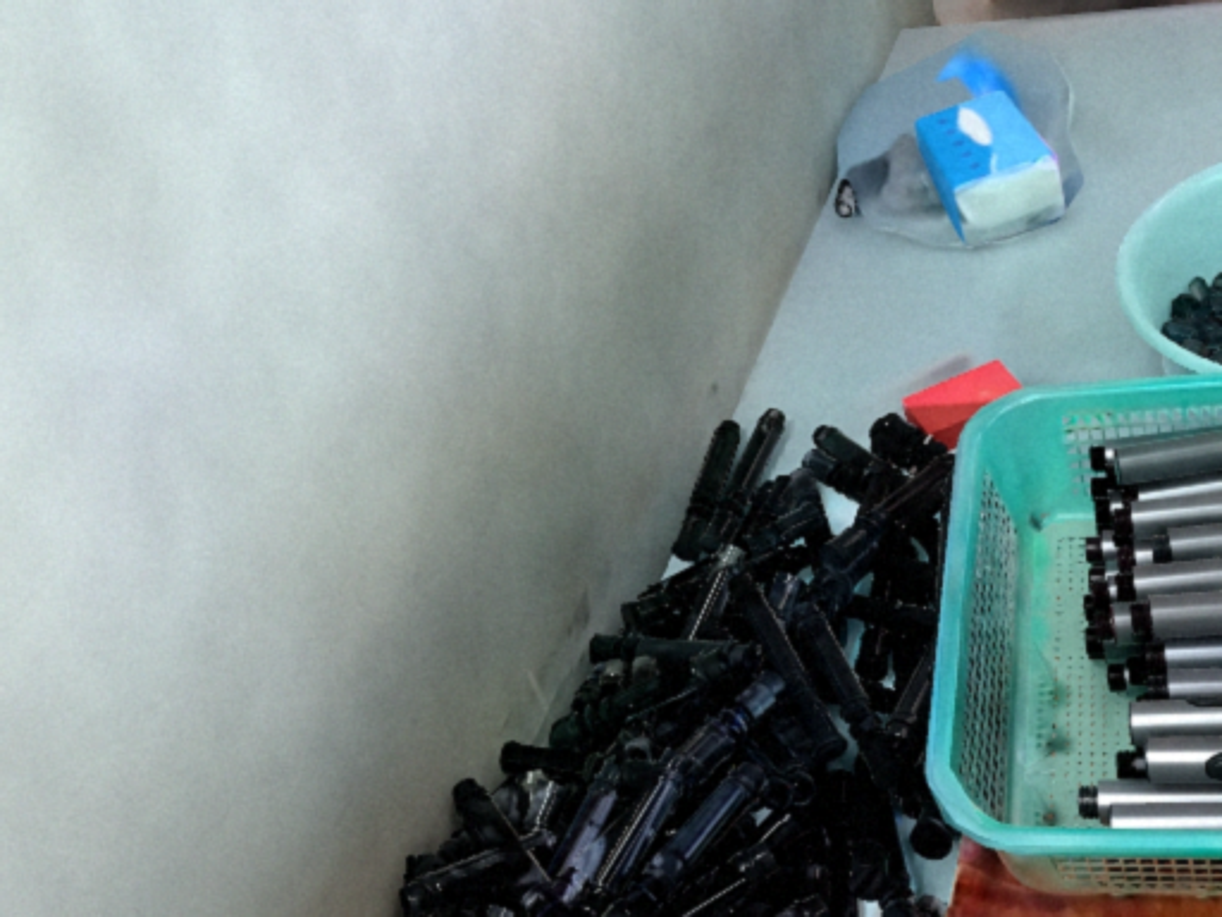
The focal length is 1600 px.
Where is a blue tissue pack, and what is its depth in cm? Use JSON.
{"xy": [986, 182], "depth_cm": 143.7}
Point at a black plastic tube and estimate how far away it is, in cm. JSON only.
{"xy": [430, 891], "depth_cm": 92.4}
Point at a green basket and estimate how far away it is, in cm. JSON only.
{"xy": [989, 445], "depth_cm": 113.7}
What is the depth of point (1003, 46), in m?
1.69
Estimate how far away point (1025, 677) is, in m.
1.08
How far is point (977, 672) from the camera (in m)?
1.04
